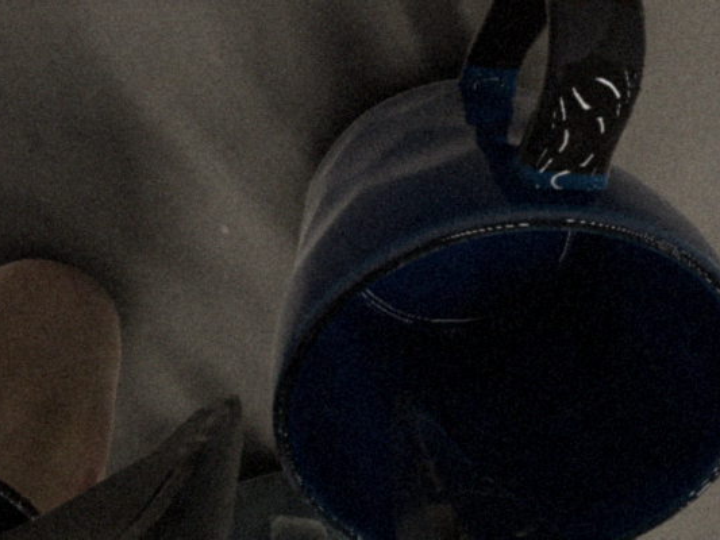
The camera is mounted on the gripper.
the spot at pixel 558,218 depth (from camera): 10.4cm
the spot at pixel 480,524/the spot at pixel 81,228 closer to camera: The spot at pixel 480,524
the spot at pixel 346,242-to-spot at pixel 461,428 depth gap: 6.3cm
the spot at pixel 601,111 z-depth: 10.0cm
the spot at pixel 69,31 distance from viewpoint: 17.0cm
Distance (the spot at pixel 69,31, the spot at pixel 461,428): 14.4cm
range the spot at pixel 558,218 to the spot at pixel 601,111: 1.6cm
